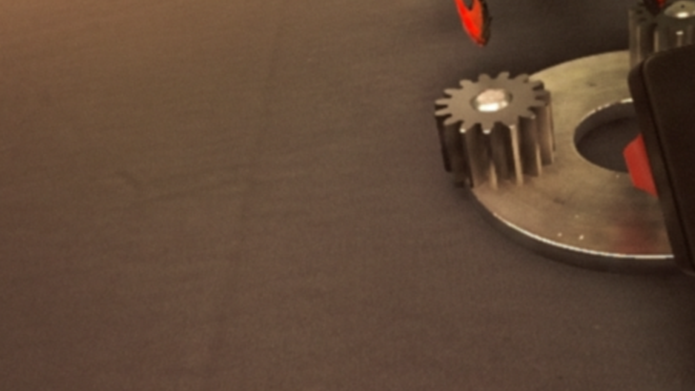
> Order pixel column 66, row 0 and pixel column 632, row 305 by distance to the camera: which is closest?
Pixel column 632, row 305
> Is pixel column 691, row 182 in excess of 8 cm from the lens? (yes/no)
Yes
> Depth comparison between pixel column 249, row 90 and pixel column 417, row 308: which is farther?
Pixel column 249, row 90
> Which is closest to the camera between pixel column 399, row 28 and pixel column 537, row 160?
Pixel column 537, row 160
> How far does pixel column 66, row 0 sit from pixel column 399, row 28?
Around 32.3 cm
